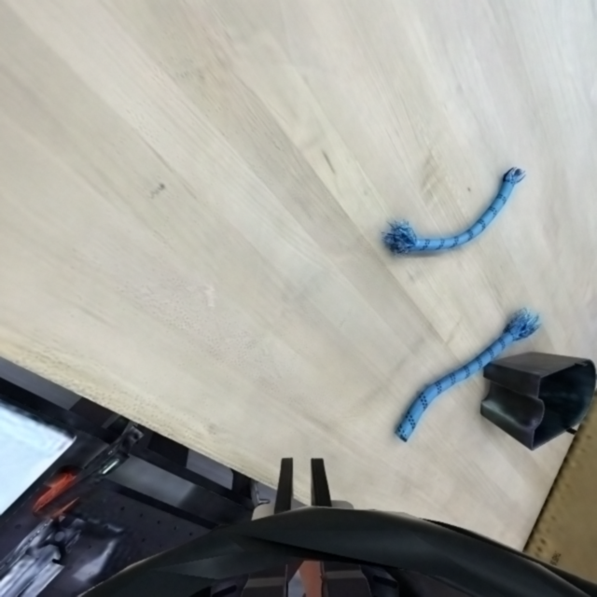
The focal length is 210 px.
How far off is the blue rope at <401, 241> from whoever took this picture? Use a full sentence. The range from the camera to the blue rope at <401, 241> is 20.2 cm.
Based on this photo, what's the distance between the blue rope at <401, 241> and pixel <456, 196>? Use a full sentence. Between the blue rope at <401, 241> and pixel <456, 196>, the distance is 12.0 cm.
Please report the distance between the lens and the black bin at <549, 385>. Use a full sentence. The picture puts the black bin at <549, 385> at a depth of 34.9 cm.
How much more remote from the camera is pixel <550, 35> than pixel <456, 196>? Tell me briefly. Depth-wise, pixel <550, 35> exceeds pixel <456, 196> by 3.9 cm.
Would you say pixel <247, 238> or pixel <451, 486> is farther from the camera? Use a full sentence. Comparing pixel <247, 238> with pixel <451, 486>, the object at greater depth is pixel <451, 486>.
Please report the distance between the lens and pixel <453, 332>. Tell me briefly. The distance between the lens and pixel <453, 332> is 27.2 cm.
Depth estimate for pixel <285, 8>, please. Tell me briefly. The distance from the camera to pixel <285, 8> is 16.1 cm.
